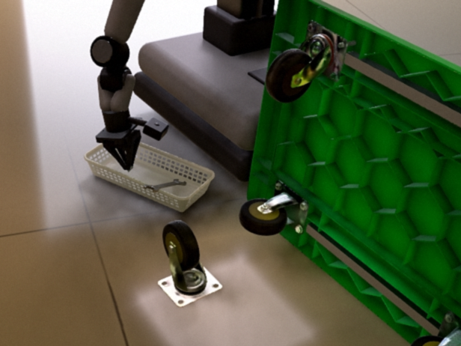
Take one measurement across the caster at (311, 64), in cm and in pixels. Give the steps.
True size ≈ 14.9 cm
Endpoints: (278, 101), (338, 35)
Size in pixels = sqrt((338 - 278)^2 + (101 - 35)^2) = 89 px
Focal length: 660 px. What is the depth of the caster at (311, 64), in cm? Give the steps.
Distance = focal length * true size / size in pixels = 660 * 14.9 / 89 = 110.5 cm
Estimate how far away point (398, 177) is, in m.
1.089
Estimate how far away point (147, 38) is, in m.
2.146
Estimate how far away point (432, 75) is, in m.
0.999
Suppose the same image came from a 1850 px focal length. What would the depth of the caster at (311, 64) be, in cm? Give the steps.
Distance = focal length * true size / size in pixels = 1850 * 14.9 / 89 = 309.7 cm
